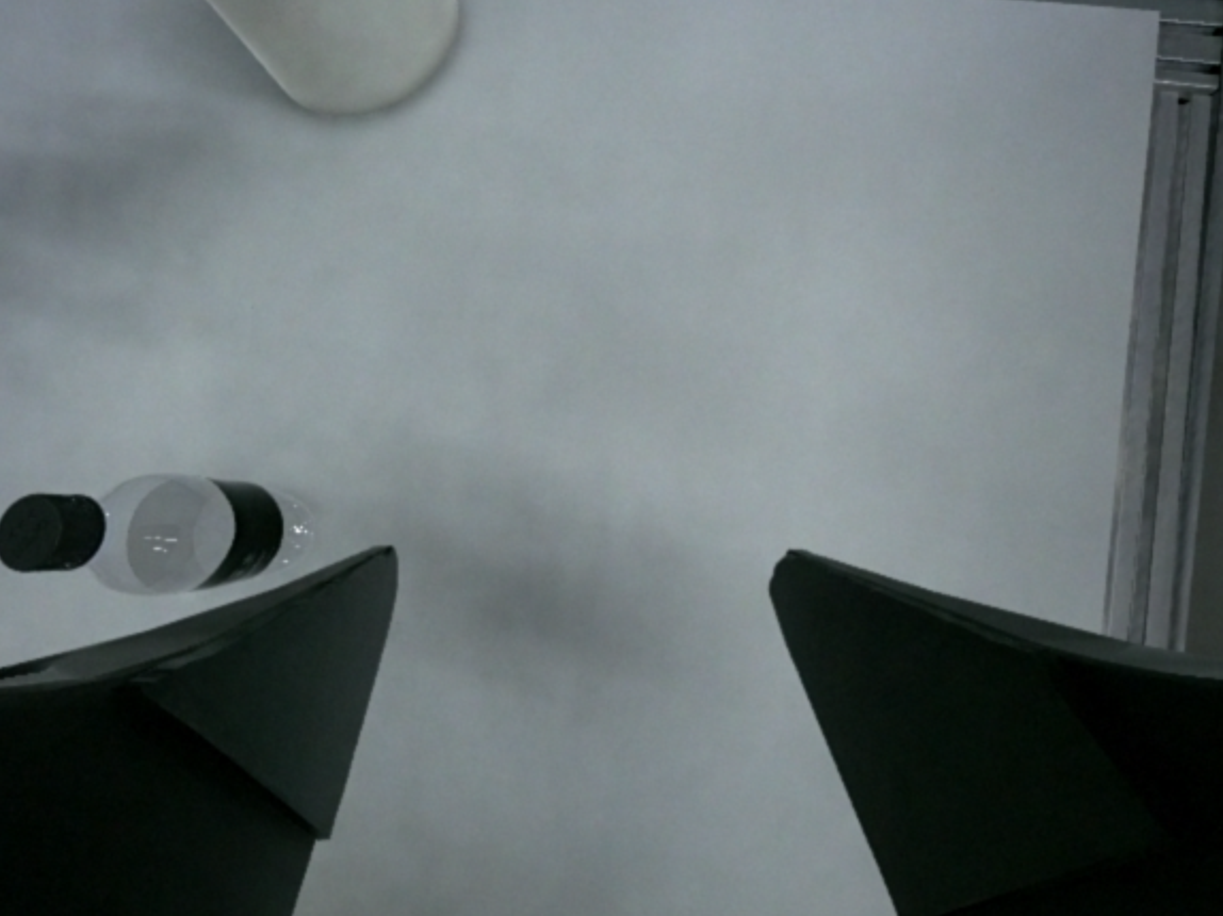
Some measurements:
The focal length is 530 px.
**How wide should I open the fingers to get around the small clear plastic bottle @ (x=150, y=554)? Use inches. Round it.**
2 in

